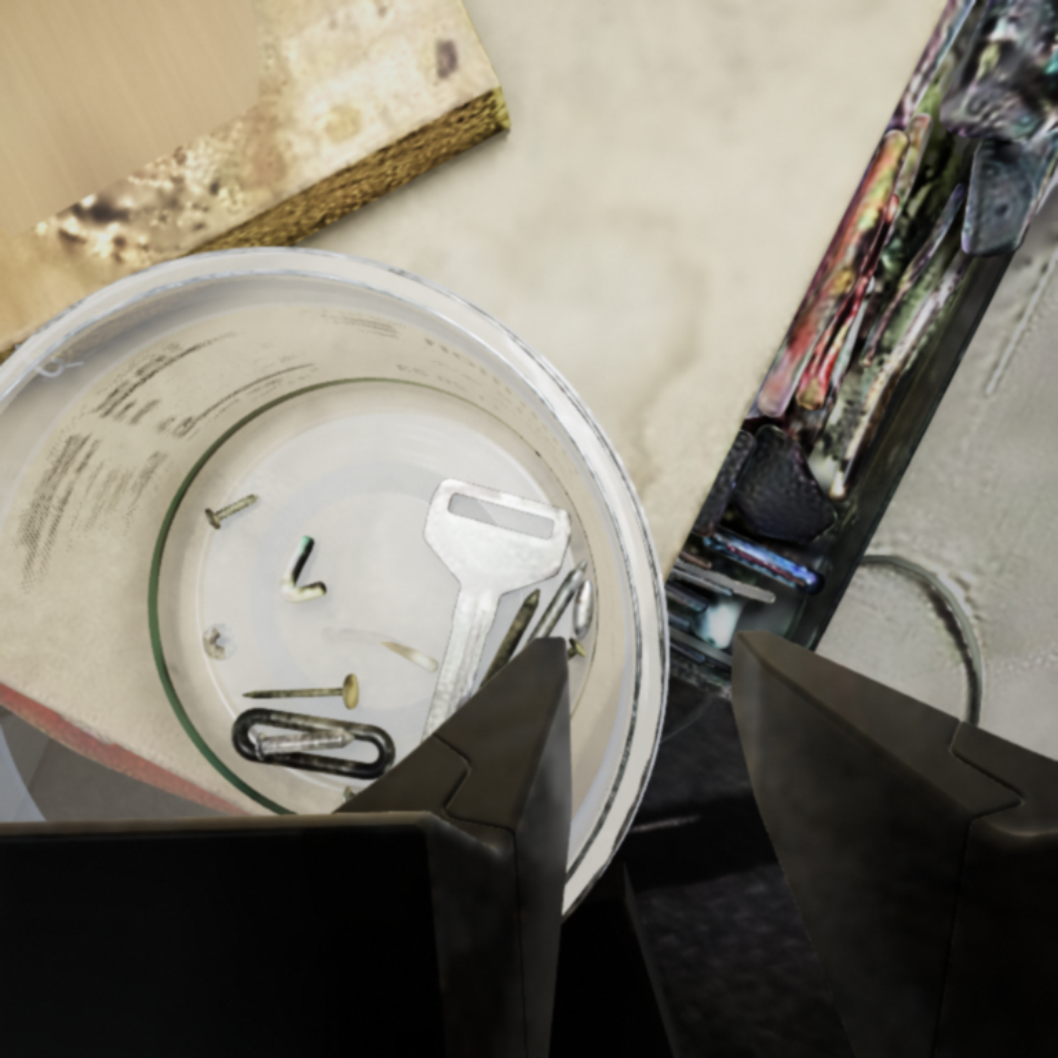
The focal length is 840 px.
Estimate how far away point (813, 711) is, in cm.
8.1
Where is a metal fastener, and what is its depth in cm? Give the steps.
Position in the image: (292, 741)
Edges: (256, 746), (349, 743)
Apparent size = √((349 − 256)² + (746 − 743)²) = 93 px
Real size ≈ 2.0 cm
Depth = focal length × real size ÷ apparent size = 840 × 2.0 ÷ 93 = 18.1 cm
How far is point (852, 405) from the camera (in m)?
0.385
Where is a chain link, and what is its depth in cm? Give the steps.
Position in the image: (289, 761)
Edges: (231, 731), (395, 756)
Apparent size = √((395 − 231)² + (756 − 731)²) = 166 px
Real size ≈ 3.7 cm
Depth = focal length × real size ÷ apparent size = 840 × 3.7 ÷ 166 = 18.7 cm
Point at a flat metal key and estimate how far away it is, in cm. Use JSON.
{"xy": [517, 565], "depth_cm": 18.1}
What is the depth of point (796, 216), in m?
0.179
